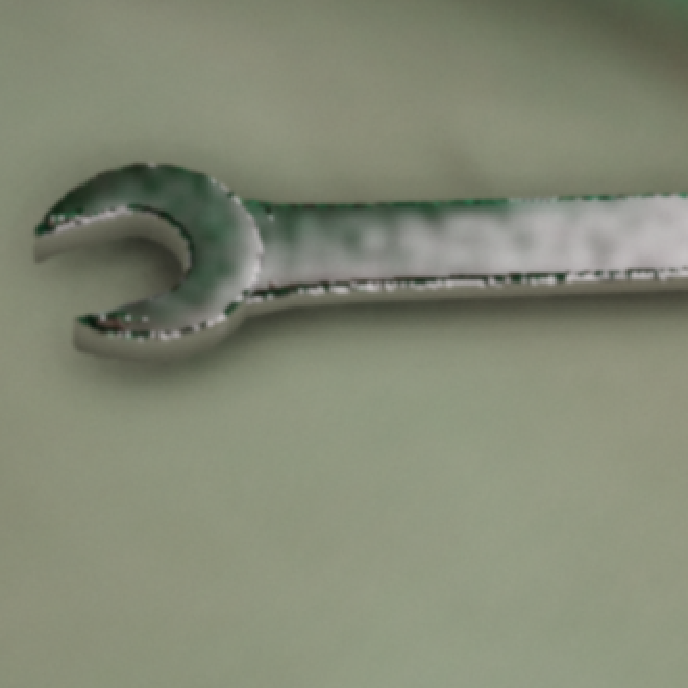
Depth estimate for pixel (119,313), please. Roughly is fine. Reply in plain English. The depth is 27 cm.
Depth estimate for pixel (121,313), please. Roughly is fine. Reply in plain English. The depth is 27 cm.
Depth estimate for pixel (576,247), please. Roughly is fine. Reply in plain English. The depth is 28 cm.
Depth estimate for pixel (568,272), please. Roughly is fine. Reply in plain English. The depth is 28 cm.
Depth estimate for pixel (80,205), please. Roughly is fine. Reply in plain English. The depth is 27 cm.
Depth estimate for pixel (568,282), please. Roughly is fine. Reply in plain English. The depth is 28 cm.
